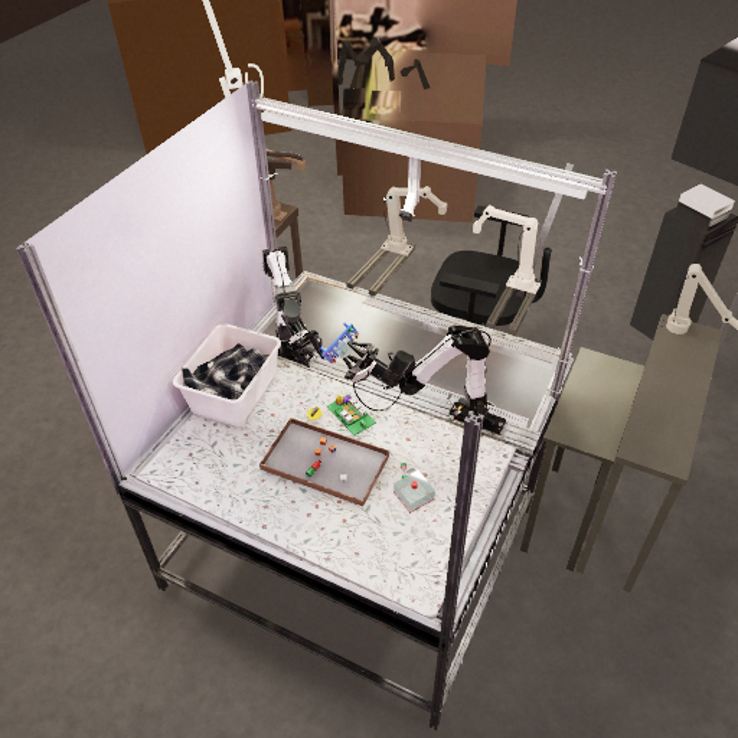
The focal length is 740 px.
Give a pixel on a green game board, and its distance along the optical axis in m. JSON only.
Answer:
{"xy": [366, 420], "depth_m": 2.675}

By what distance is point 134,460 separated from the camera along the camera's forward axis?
2.61 metres

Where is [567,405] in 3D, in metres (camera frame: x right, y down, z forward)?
(0.730, 0.135, 2.712)

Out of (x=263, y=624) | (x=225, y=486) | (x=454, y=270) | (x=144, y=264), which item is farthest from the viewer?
(x=454, y=270)

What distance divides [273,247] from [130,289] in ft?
2.54

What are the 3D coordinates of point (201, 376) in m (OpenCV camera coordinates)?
(-0.619, 0.029, 2.716)

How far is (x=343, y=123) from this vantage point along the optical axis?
2.39 m

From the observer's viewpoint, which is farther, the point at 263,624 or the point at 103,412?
the point at 263,624

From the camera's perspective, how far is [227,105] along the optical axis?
2.42 metres

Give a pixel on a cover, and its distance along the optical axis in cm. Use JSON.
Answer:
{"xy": [414, 485], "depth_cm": 239.2}

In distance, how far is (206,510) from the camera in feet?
7.94

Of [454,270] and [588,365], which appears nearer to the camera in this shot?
[588,365]

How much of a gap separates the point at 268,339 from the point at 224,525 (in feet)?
2.37

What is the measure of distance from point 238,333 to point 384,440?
69.5 cm

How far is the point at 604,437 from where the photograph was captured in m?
2.60

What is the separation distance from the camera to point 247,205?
2720mm

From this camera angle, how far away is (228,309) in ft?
9.31

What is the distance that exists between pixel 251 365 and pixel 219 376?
0.451ft

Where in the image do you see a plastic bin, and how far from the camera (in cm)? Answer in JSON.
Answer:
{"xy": [221, 342], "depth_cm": 283.0}

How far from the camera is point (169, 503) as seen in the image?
2444mm
